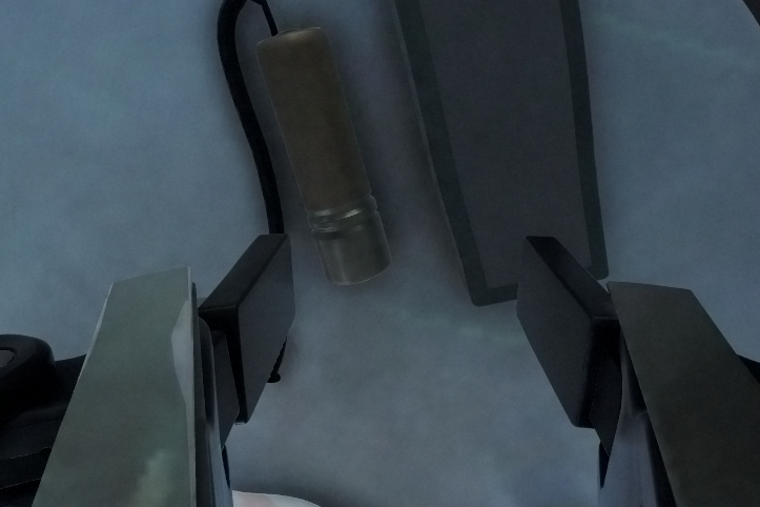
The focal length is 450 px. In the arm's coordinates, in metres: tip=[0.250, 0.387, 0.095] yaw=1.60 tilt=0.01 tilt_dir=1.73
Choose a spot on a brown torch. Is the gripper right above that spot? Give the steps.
Brown torch: pixel (314, 125)
Where the gripper would land: (396, 187)
Error right in the image ≈ -0.028 m
Error up in the image ≈ 0.028 m
Image right, in the arm's axes = (cos(yaw), sin(yaw)) = (cos(1.60), sin(1.60)) = (-0.029, 1.000)
Image up, in the arm's axes = (-sin(yaw), cos(yaw)) = (-1.000, -0.029)
Move = error right × image right + error up × image up = -0.028 × (-0.029, 1.000) + 0.028 × (-1.000, -0.029) = (-0.027, -0.029) m
Target = tip + move = (0.250, 0.387) + (-0.027, -0.029) = (0.223, 0.358) m
Distance to move = √((-0.027)² + (-0.029)²) = 0.040 m
Lined up (within 0.02 m)? 0.040 ≥ 0.02, so no
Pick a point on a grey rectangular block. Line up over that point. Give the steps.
Grey rectangular block: pixel (493, 126)
Where the gripper would land: (396, 187)
Error right in the image ≈ 0.030 m
Error up in the image ≈ 0.028 m
Image right, in the arm's axes = (cos(yaw), sin(yaw)) = (cos(1.60), sin(1.60)) = (-0.029, 1.000)
Image up, in the arm's axes = (-sin(yaw), cos(yaw)) = (-1.000, -0.029)
Move = error right × image right + error up × image up = 0.030 × (-0.029, 1.000) + 0.028 × (-1.000, -0.029) = (-0.029, 0.029) m
Target = tip + move = (0.250, 0.387) + (-0.029, 0.029) = (0.221, 0.416) m
Distance to move = √((-0.029)² + 0.029²) = 0.041 m
Lined up to begin with (within 0.02 m)? 0.041 ≥ 0.02, so no
